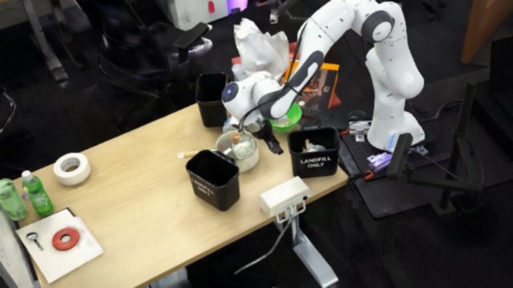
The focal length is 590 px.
1. Next, the distance between the white pot at (250, 160) and the white rectangular sheet at (55, 259). Measure in cm.
79 cm
2. the black bin at (224, 177), width
Measure in cm.
23 cm
3. How far back from the lens is the black landfill bin at (305, 163), in cm?
218 cm
